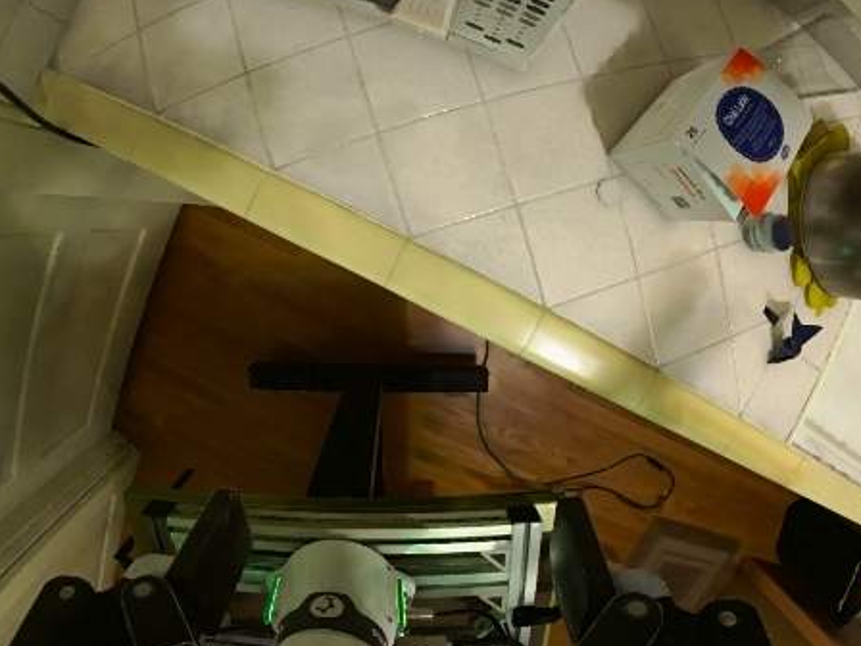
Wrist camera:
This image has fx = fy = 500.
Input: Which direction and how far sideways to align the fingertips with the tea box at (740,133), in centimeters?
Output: right by 25.8 centimeters
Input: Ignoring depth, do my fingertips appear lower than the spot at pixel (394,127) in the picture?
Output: yes
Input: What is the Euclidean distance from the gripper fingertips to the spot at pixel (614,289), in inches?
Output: 16.7 inches
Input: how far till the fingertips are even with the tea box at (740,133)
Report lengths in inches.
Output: 10.1 inches
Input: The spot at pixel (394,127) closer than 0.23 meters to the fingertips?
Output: no
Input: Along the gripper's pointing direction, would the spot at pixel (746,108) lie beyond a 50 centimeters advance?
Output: no
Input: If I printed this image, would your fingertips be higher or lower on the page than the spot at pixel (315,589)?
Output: higher
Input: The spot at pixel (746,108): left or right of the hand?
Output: right
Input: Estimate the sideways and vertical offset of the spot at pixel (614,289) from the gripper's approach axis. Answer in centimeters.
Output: right by 19.3 centimeters and down by 3.2 centimeters
